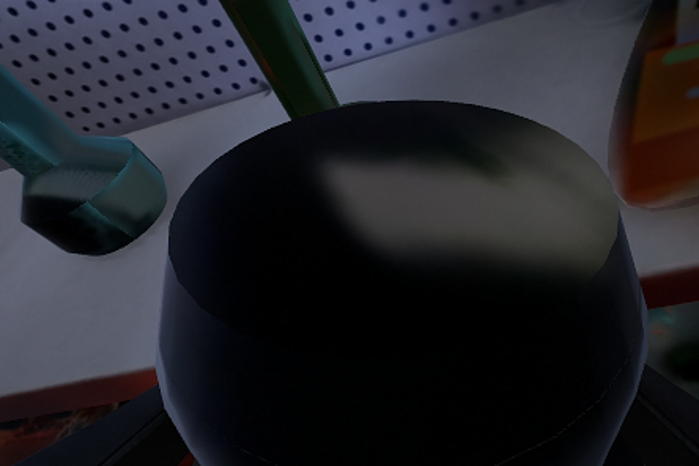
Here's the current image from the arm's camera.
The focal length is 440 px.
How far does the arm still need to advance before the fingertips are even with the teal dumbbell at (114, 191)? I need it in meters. 0.164 meters along the approach axis.
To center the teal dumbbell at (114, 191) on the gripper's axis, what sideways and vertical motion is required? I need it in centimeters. It's 17.7 centimeters to the left and 3.7 centimeters down.
